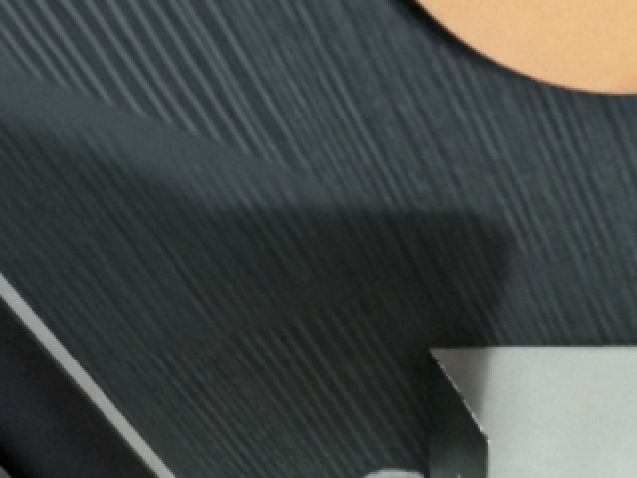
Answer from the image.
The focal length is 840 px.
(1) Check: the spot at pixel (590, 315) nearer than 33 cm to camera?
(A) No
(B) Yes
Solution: (B) Yes
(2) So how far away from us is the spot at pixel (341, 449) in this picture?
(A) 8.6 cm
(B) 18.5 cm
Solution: (B) 18.5 cm
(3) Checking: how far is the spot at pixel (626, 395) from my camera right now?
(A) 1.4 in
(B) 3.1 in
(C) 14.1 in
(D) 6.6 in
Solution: (D) 6.6 in
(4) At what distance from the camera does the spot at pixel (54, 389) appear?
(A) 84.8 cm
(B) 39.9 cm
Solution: (B) 39.9 cm
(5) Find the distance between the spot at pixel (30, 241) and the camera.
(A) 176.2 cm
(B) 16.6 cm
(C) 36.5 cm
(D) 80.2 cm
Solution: (B) 16.6 cm
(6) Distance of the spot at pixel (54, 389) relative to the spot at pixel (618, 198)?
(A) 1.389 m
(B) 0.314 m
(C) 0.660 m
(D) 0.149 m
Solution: (B) 0.314 m
